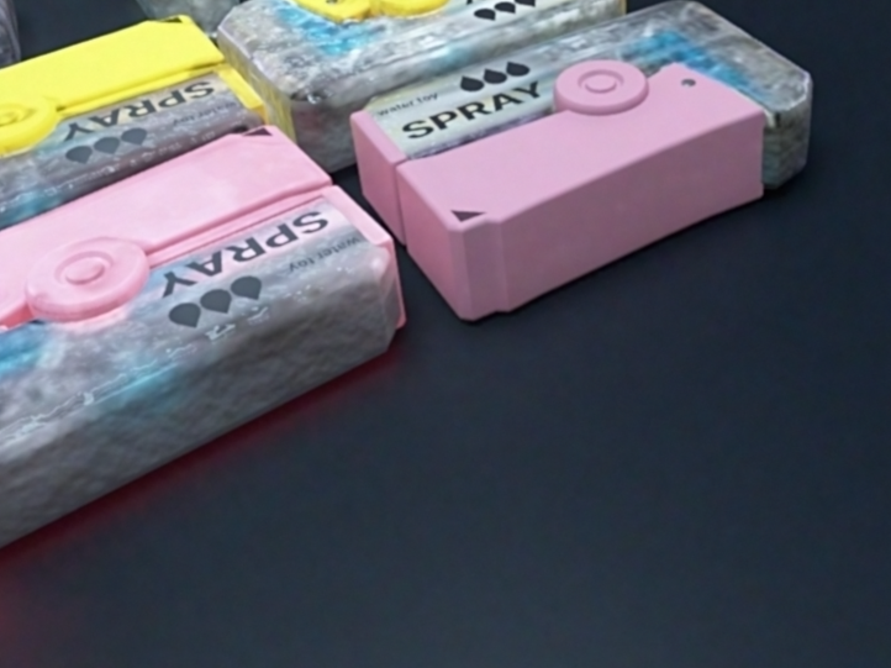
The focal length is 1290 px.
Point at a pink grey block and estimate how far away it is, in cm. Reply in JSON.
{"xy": [459, 154], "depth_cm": 25.5}
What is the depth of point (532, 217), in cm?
24.3
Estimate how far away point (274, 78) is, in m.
0.29
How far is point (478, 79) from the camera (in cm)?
28.1
